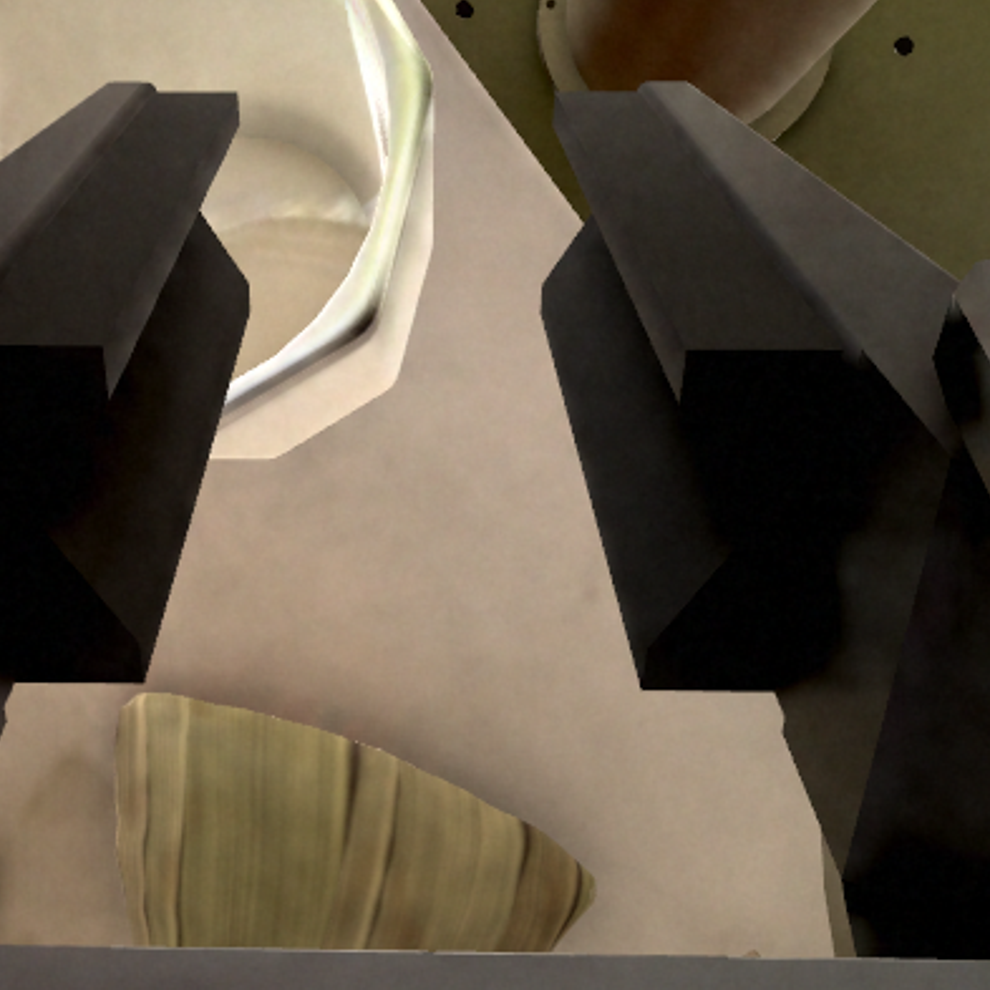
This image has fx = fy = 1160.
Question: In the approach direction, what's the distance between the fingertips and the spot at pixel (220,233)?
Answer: 11.2 centimeters.

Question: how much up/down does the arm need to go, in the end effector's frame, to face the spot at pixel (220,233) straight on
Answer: Down: 4.3 centimeters.

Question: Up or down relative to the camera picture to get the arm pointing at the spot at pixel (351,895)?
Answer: Down.

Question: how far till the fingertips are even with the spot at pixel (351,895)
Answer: 6.0 centimeters.

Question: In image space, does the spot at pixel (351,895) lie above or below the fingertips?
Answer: Below.

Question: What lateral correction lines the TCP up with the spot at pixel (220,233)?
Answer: Left: 3.4 centimeters.

